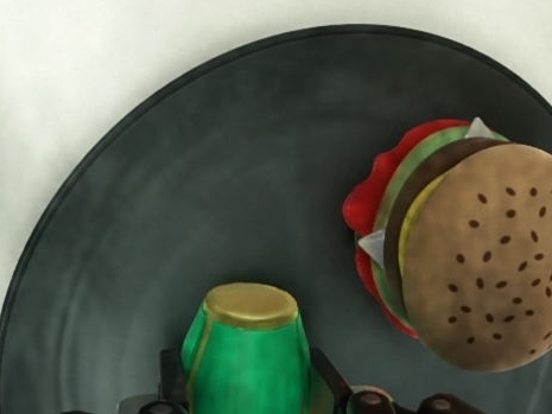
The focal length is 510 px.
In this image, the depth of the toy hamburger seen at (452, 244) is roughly 123 millimeters.
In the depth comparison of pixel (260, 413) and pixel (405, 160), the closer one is pixel (260, 413).
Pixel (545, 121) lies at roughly 167 millimeters from the camera.
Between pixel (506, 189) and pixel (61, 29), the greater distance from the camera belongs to pixel (61, 29).
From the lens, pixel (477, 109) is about 177 millimeters away.
